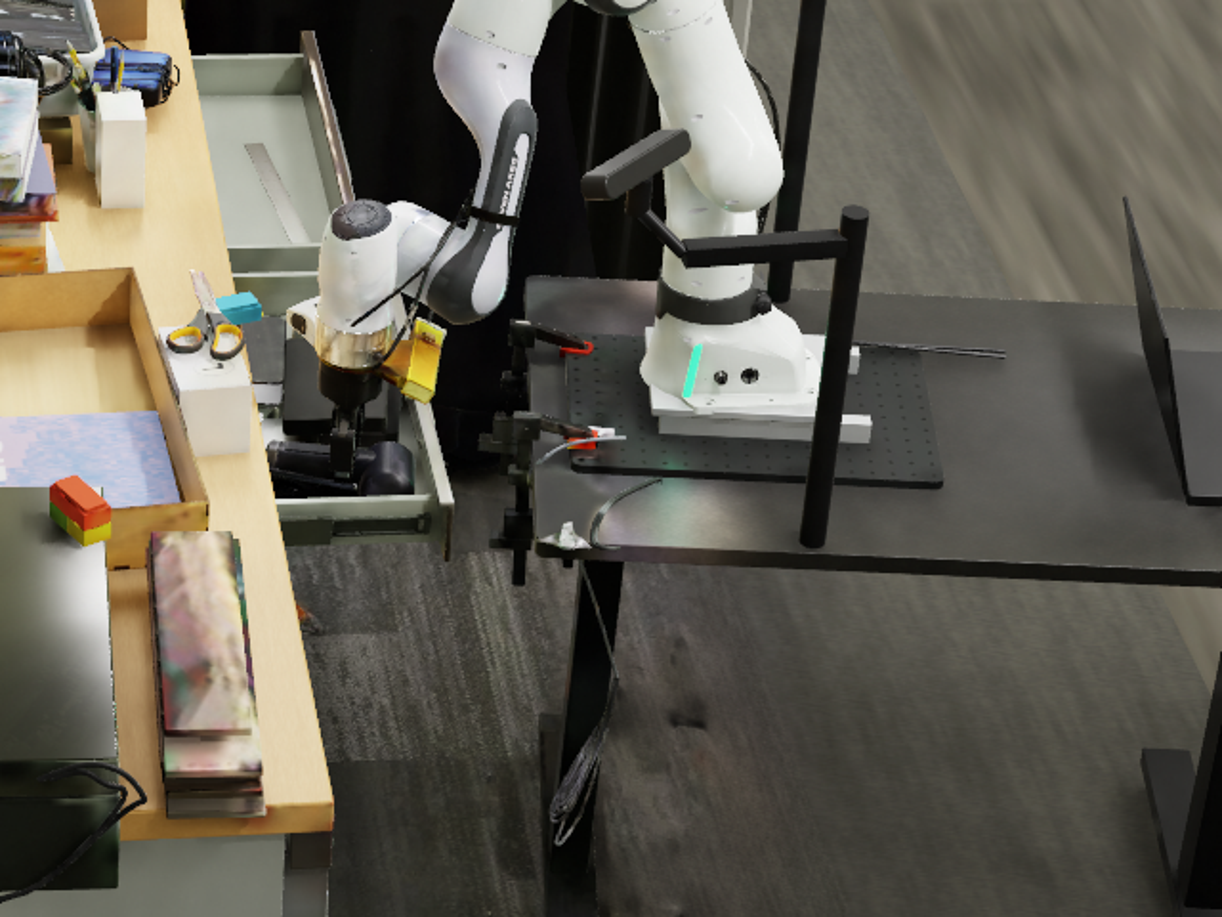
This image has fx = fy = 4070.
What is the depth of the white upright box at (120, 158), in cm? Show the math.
Real size ≈ 14.0 cm
Edge pixels: (120, 94), (120, 208)
Size in the image = 208 - 94 = 114 px
Distance from the camera = focal length · real size / size in the image = 4070 · 14.0 / 114 = 499.8 cm
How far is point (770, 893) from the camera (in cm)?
551.2
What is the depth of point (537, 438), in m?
4.941
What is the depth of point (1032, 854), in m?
5.628
